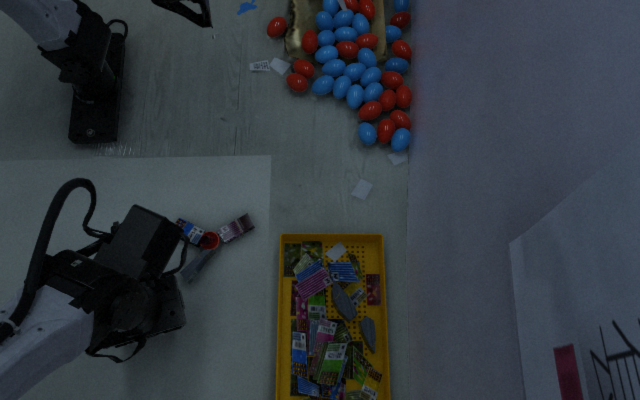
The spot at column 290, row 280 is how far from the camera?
29.4 inches
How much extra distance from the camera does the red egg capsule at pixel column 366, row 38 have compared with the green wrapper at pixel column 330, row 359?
6.7 inches
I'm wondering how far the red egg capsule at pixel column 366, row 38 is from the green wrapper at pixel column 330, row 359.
20.3 inches
